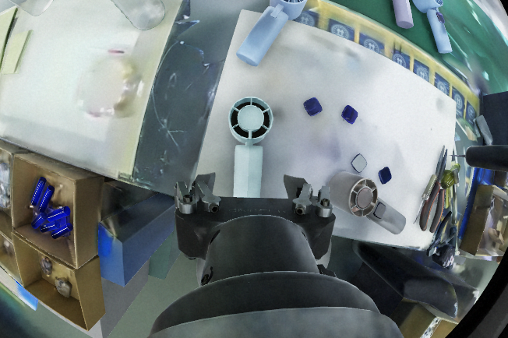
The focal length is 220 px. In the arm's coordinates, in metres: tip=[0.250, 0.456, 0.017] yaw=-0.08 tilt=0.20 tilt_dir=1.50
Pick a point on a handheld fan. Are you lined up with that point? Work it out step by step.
Handheld fan: pixel (243, 114)
Spot straight below the gripper: (248, 172)
Offset right in the picture ≈ -0.007 m
Offset up in the picture ≈ 0.068 m
Picture right, in the arm's axes = (cos(yaw), sin(yaw)) = (cos(-0.08), sin(-0.08)) = (0.997, -0.080)
Picture up, in the arm's axes = (-sin(yaw), cos(yaw)) = (0.080, 0.997)
Move = offset right × picture right + offset up × picture up = -0.007 × (0.997, -0.080) + 0.068 × (0.080, 0.997) = (-0.002, 0.068) m
New position = tip + move = (0.250, 0.456) + (-0.002, 0.068) = (0.248, 0.524) m
Length of the move = √((-0.002)² + 0.068²) = 0.068 m
Lined up (within 0.02 m)? 0.068 ≥ 0.02, so no
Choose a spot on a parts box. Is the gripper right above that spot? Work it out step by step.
Parts box: pixel (85, 279)
Spot straight below the gripper: (248, 172)
Offset right in the picture ≈ -0.289 m
Offset up in the picture ≈ -0.209 m
Picture right, in the arm's axes = (cos(yaw), sin(yaw)) = (cos(-0.08), sin(-0.08)) = (0.997, -0.080)
Picture up, in the arm's axes = (-sin(yaw), cos(yaw)) = (0.080, 0.997)
Move = offset right × picture right + offset up × picture up = -0.289 × (0.997, -0.080) + (-0.209) × (0.080, 0.997) = (-0.305, -0.185) m
New position = tip + move = (0.250, 0.456) + (-0.305, -0.185) = (-0.055, 0.271) m
Length of the move = √((-0.305)² + (-0.185)²) = 0.357 m
Lined up (within 0.02 m)? 0.357 ≥ 0.02, so no
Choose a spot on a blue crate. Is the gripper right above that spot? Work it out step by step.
Blue crate: pixel (124, 240)
Spot straight below the gripper: (248, 172)
Offset right in the picture ≈ -0.222 m
Offset up in the picture ≈ -0.139 m
Picture right, in the arm's axes = (cos(yaw), sin(yaw)) = (cos(-0.08), sin(-0.08)) = (0.997, -0.080)
Picture up, in the arm's axes = (-sin(yaw), cos(yaw)) = (0.080, 0.997)
Move = offset right × picture right + offset up × picture up = -0.222 × (0.997, -0.080) + (-0.139) × (0.080, 0.997) = (-0.232, -0.121) m
New position = tip + move = (0.250, 0.456) + (-0.232, -0.121) = (0.018, 0.335) m
Length of the move = √((-0.232)² + (-0.121)²) = 0.262 m
Lined up (within 0.02 m)? 0.262 ≥ 0.02, so no
